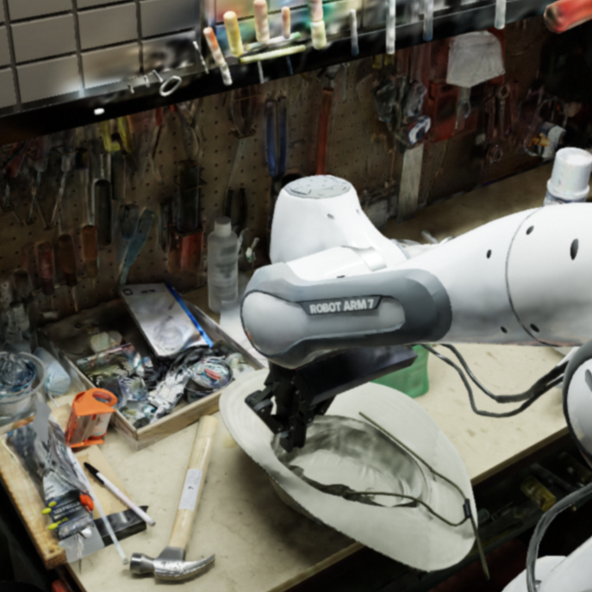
* **sensor-to-hammer at pixel 166,570 distance:** 123 centimeters.
* **more remote of the flat rectangular package at pixel 177,327 and the clear plastic bag at pixel 42,447:** The flat rectangular package.
* **the point at 114,481 depth (from camera):** 135 centimeters.
* **the point at 302,39 distance from lens:** 129 centimeters.
* **the point at 407,334 distance to camera:** 80 centimeters.
* **the flat rectangular package at pixel 177,327 distance from the point at 407,334:** 85 centimeters.
